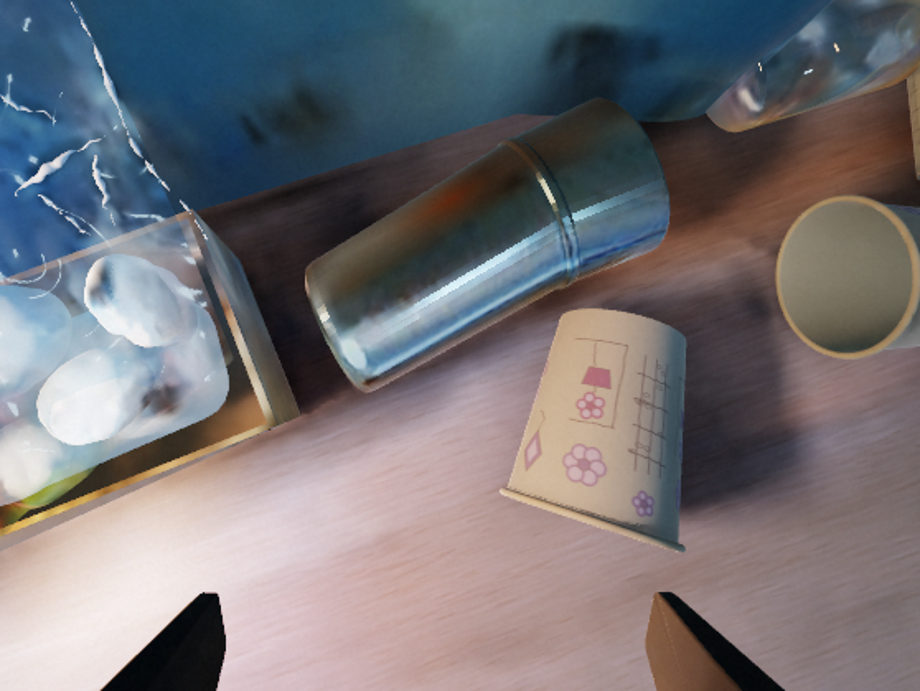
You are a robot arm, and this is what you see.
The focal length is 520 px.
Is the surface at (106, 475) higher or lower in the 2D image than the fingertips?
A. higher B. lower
A
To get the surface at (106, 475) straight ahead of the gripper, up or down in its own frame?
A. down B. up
A
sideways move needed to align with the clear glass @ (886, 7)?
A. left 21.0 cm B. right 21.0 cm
B
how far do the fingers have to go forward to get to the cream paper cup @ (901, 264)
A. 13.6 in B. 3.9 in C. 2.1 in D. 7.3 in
D
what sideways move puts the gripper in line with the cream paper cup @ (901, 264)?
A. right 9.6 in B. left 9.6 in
A
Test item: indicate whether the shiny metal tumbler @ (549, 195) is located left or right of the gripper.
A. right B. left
A
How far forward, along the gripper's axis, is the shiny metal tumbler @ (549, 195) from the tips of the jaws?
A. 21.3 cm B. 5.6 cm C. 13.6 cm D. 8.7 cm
C
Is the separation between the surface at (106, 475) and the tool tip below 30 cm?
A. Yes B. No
A
